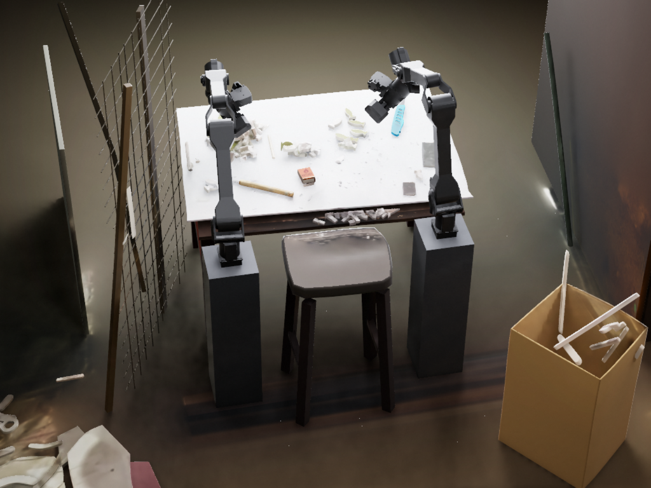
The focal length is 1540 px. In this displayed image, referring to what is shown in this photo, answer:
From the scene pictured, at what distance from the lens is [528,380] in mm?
4279

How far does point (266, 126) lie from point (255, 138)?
0.073 meters

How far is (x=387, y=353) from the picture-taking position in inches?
174.42

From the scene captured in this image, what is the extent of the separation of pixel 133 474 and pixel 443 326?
3.290 feet

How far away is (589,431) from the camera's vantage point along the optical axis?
420.6 cm

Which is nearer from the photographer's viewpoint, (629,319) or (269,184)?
(629,319)

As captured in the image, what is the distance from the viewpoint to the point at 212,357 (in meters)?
4.476

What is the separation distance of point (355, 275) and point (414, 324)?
43.8cm

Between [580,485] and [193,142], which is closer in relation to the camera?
[580,485]

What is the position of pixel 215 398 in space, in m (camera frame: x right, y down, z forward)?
(-0.325, 0.456, 4.562)

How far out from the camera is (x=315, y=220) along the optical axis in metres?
4.476

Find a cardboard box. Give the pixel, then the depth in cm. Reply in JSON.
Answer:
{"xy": [576, 363], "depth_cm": 420.2}

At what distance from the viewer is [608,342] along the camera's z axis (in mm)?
4270

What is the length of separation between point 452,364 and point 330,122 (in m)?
0.843

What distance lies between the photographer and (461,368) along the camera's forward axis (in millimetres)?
4700

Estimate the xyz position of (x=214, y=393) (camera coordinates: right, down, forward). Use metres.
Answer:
(-0.330, 0.445, 4.579)

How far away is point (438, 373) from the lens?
4693mm

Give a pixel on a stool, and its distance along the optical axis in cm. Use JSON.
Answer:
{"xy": [362, 271], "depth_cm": 429.1}
